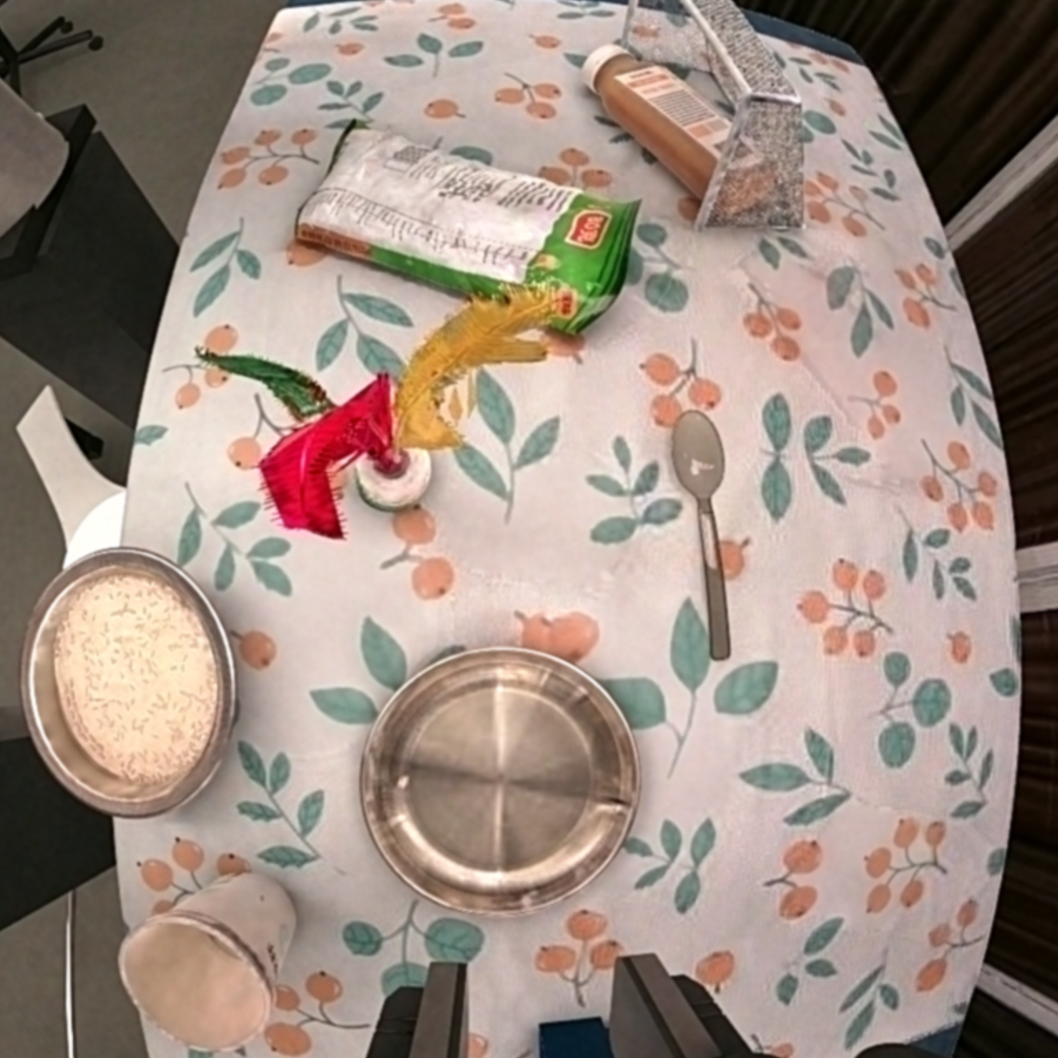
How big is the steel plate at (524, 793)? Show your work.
Real size ≈ 13.9 cm
Edge pixels: (366, 826), (634, 736)
Size in pixels = √((634 - 366)² + (826 - 736)²) = 283 px
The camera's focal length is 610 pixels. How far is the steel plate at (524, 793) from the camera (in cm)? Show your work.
Distance from the camera = focal length · real size / size in pixels = 610 · 13.9 / 283 = 30.0 cm
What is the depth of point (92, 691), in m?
0.27
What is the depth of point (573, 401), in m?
0.32
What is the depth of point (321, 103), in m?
0.34
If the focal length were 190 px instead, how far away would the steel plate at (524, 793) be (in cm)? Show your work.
Distance from the camera = focal length · real size / size in pixels = 190 · 13.9 / 283 = 9.3 cm
